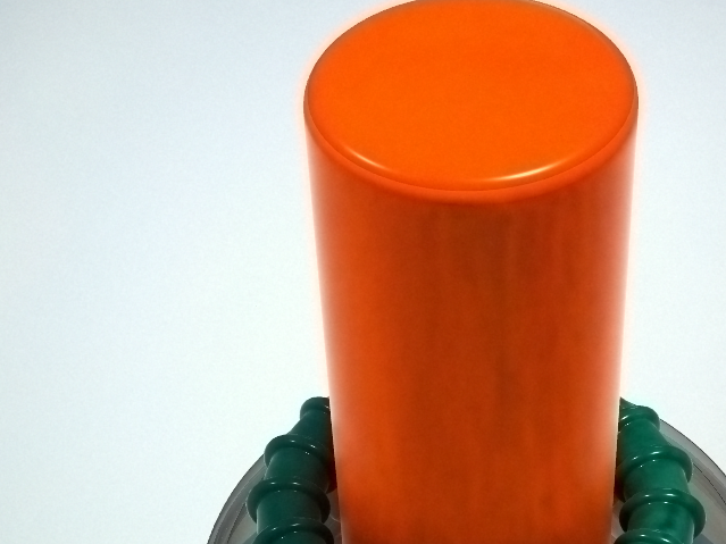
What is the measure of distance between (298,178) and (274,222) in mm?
17

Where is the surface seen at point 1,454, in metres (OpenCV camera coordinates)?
(-0.078, 0.040, 0.516)

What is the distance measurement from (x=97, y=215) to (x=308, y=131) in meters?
0.29

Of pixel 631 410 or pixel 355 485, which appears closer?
pixel 355 485

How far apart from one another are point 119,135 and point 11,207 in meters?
0.04

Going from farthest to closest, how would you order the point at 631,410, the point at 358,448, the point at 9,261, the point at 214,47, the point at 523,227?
the point at 214,47 → the point at 9,261 → the point at 631,410 → the point at 358,448 → the point at 523,227

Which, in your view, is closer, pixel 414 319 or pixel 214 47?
pixel 414 319

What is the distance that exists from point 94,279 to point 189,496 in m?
0.07

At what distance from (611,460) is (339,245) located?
2.20 inches

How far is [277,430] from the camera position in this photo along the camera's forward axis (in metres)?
0.52

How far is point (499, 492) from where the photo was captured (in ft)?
1.01

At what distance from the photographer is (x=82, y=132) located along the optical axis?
600 millimetres

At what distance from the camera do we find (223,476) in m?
0.51

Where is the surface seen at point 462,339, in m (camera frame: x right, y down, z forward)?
(0.012, 0.008, 0.290)

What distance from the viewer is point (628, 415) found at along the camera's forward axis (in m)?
0.35

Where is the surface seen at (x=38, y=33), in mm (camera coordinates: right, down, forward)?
(-86, -63, 633)

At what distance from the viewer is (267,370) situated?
1.746 feet

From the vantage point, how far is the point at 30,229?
1.878 ft

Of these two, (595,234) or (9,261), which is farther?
(9,261)

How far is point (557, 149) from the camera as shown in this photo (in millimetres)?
279

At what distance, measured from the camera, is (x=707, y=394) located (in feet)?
1.71

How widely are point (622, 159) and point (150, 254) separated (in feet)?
0.95

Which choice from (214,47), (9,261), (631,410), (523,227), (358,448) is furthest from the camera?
(214,47)
